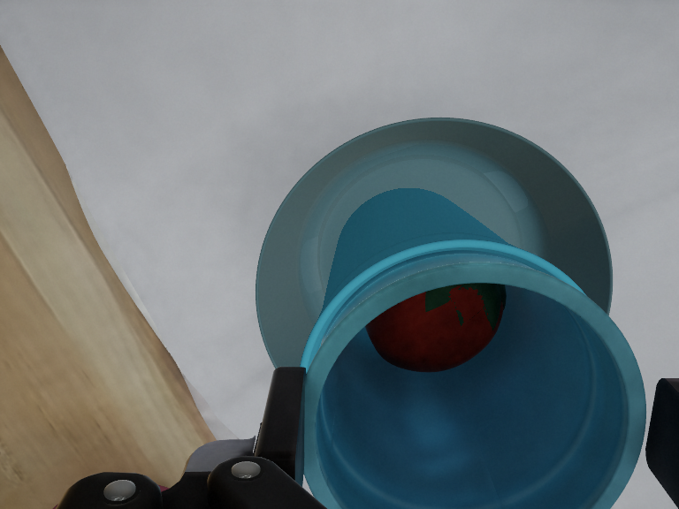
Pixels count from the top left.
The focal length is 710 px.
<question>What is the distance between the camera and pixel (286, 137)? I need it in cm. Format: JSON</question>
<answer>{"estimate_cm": 27.2}</answer>
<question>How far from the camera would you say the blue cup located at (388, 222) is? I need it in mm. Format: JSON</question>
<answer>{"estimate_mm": 209}</answer>
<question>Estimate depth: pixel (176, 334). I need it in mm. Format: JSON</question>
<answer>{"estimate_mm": 295}</answer>
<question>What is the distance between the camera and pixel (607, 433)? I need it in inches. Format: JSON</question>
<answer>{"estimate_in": 6.4}</answer>
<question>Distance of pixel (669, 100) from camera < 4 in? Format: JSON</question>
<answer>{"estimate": false}</answer>
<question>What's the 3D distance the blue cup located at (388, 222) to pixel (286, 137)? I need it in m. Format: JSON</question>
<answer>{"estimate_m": 0.081}</answer>
